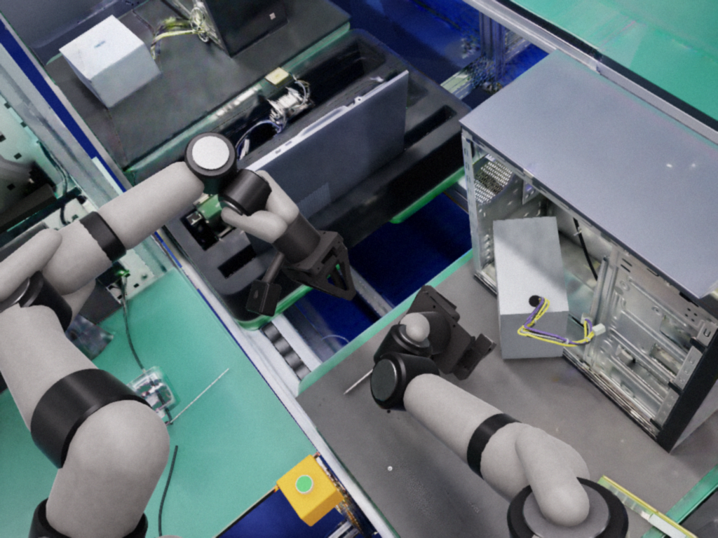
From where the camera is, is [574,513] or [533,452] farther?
[533,452]

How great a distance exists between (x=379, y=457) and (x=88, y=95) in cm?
106.4

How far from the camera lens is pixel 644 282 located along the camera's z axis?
696 mm

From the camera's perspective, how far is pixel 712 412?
907mm

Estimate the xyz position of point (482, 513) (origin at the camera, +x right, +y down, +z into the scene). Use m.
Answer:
(0.164, 0.324, 0.903)

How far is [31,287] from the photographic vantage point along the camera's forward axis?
0.729 meters

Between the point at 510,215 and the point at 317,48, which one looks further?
the point at 317,48

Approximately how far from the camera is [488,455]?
1.989ft

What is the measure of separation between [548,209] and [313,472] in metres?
0.553

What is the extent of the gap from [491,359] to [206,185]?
0.482 m

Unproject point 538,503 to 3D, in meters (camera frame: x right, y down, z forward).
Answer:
(0.135, 0.177, 0.514)

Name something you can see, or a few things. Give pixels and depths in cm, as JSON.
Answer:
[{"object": "dark grey side panel", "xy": [345, 142], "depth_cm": 108.8}]

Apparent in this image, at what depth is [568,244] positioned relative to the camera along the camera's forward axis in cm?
108.1

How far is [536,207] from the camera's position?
3.511 ft

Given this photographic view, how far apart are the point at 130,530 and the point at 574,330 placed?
0.675 metres

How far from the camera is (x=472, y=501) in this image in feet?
2.997

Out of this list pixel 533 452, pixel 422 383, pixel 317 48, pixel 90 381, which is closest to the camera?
pixel 533 452

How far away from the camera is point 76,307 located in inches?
31.51
